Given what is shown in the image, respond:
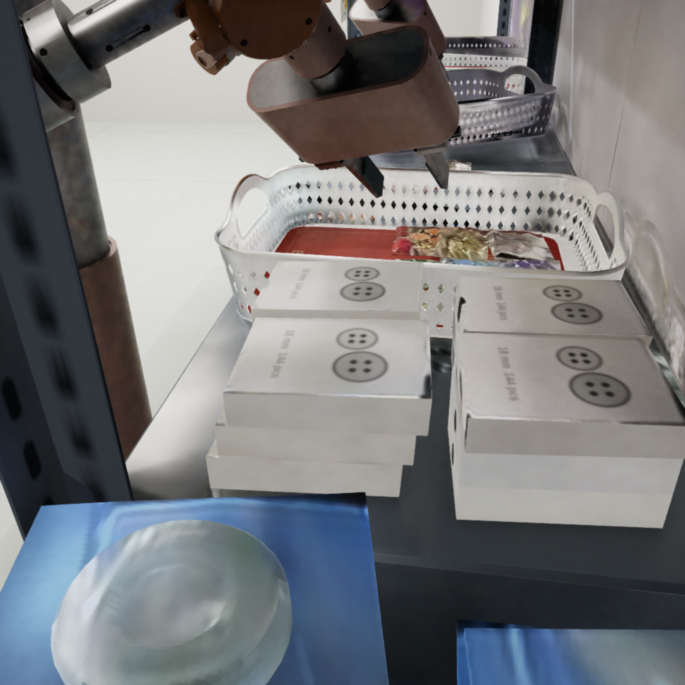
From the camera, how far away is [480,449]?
0.35 m

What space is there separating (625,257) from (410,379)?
252 mm

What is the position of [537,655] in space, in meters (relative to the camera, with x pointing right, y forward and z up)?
(0.065, 0.222, -0.104)

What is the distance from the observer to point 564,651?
223 mm

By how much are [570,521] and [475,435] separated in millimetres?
83

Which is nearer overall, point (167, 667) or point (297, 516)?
point (167, 667)

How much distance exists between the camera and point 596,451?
0.34m

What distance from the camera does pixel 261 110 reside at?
1.663ft

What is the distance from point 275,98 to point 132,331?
57.3cm

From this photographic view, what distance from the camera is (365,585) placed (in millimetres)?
245

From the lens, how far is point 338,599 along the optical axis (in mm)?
239

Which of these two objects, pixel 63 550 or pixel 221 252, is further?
pixel 221 252

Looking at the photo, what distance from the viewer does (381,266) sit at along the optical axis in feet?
1.62

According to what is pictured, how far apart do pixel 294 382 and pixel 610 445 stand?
16.8 centimetres

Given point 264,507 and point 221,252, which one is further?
point 221,252

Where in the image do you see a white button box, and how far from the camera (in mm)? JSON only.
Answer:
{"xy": [539, 397], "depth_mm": 352}

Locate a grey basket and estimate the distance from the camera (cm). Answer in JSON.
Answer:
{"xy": [524, 110], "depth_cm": 107.7}

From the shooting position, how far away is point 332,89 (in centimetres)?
48.1

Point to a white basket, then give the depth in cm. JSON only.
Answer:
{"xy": [583, 261], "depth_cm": 65.6}

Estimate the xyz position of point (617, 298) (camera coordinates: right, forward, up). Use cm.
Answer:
(18.5, 45.0, 3.0)
